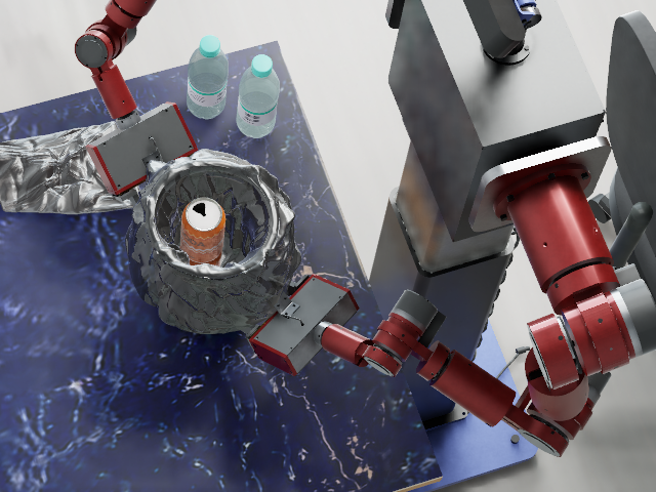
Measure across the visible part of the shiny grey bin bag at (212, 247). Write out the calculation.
Physical size: about 27.6 cm
Opposite edges: (196, 151), (227, 331)
Apparent size = sqrt((227 - 196)^2 + (331 - 151)^2) = 183 px
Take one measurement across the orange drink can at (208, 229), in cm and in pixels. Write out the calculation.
Physical size: about 6.4 cm
Opposite edges: (181, 228), (224, 231)
Apparent size = sqrt((224 - 181)^2 + (231 - 228)^2) = 43 px
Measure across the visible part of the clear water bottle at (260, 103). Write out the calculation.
Physical size: about 6.2 cm
Opposite edges: (237, 100), (276, 105)
Apparent size = sqrt((276 - 237)^2 + (105 - 100)^2) = 39 px
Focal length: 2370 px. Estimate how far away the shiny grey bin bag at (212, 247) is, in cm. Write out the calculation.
Distance from the camera = focal length * physical size / apparent size = 2370 * 27.6 / 183 = 357.4 cm
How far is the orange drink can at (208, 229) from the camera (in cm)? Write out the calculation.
Distance from the camera = focal length * physical size / apparent size = 2370 * 6.4 / 43 = 352.7 cm
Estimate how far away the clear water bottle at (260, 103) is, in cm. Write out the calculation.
Distance from the camera = focal length * physical size / apparent size = 2370 * 6.2 / 39 = 376.8 cm
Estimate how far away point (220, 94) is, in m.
3.798
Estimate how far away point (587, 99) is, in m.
3.240
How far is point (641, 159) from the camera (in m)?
3.890
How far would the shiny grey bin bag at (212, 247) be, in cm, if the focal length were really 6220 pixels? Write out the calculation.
Distance from the camera = focal length * physical size / apparent size = 6220 * 27.6 / 183 = 938.1 cm
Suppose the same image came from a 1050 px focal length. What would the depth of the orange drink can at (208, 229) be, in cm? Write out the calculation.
Distance from the camera = focal length * physical size / apparent size = 1050 * 6.4 / 43 = 156.3 cm
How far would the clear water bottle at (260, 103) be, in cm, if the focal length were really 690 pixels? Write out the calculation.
Distance from the camera = focal length * physical size / apparent size = 690 * 6.2 / 39 = 109.7 cm
